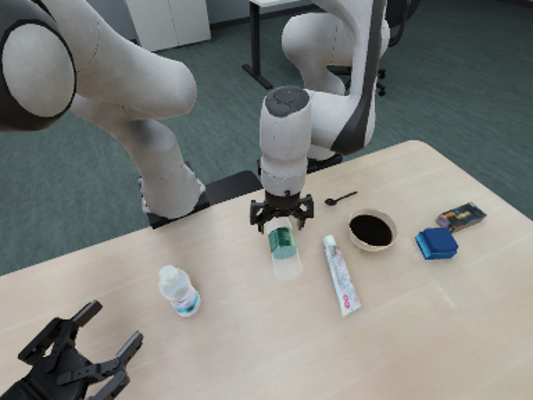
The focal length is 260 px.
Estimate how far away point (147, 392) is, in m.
0.49
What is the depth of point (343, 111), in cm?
43.3
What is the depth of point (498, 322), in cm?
54.7
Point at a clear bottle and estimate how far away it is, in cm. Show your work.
Pixel: (283, 271)
Edges: (270, 251), (296, 244)
Apparent span = sqrt((296 - 270)^2 + (251 - 244)^2) = 27 px
Actual span: about 6.3 cm
Depth = focal length * actual span / apparent span = 260 * 6.3 / 27 = 60.7 cm
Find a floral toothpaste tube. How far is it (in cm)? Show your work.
Pixel: (343, 293)
Edges: (334, 244), (351, 310)
Apparent span = sqrt((351 - 334)^2 + (310 - 244)^2) = 68 px
Actual span: about 15.0 cm
Depth = focal length * actual span / apparent span = 260 * 15.0 / 68 = 57.4 cm
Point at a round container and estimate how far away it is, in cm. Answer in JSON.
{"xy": [367, 235], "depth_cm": 65.5}
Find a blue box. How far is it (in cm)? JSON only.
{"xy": [435, 243], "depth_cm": 61.9}
